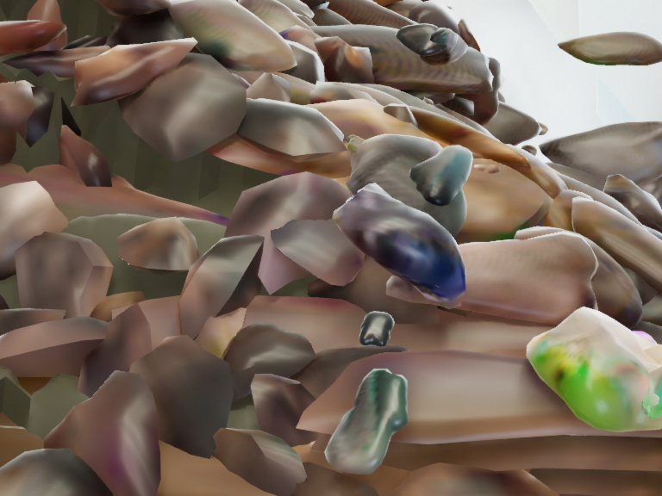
Quick one: depth of the point at (46,483)? Round it. Answer: 0.33m
From where this photo was taken, how far away is the point at (622,217)? Round it. Answer: 0.47m
distance camera the point at (217,15)
Round it. Answer: 0.56m
I'd like to know the distance between the point at (652,270) and the point at (217,15). Round it. Answer: 0.21m
depth of the point at (660,97)
Round it. Answer: 0.69m
Work out how far the point at (660,97) is from the point at (622,217). Round it. Answer: 0.24m
Quick one: depth of the point at (312,69)? Round it. Answer: 0.56m
Does the point at (652,270) or the point at (498,9) sit farther from the camera? Answer: the point at (498,9)
